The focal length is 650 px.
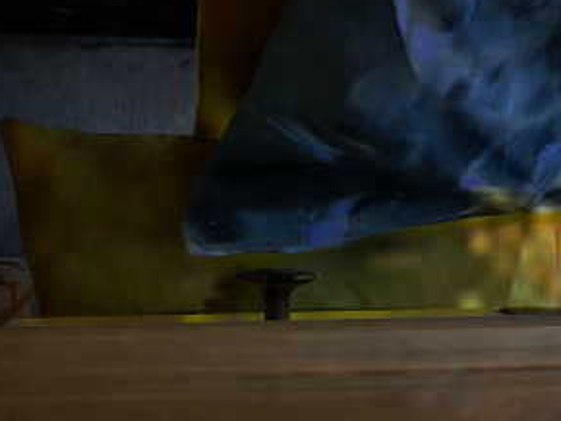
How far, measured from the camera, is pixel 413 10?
181 millimetres

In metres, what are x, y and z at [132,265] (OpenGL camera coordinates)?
(-0.097, -0.036, -0.418)

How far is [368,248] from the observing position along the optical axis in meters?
0.460

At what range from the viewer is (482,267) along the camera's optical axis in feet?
1.602

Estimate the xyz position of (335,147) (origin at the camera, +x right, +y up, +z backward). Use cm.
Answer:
(2.1, 2.5, -25.8)

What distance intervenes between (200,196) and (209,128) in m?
0.165

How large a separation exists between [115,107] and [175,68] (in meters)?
0.108

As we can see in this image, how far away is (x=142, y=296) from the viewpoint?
420 mm

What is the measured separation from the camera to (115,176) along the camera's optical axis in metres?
0.420

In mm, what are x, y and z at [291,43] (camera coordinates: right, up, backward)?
(3, 54, -209)

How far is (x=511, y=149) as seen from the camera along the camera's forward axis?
248 millimetres

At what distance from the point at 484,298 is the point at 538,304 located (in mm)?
49

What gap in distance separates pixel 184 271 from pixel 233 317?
0.492ft

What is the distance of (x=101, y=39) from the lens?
0.909m

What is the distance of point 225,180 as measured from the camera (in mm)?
323

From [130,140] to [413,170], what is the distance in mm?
249

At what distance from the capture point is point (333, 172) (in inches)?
11.54
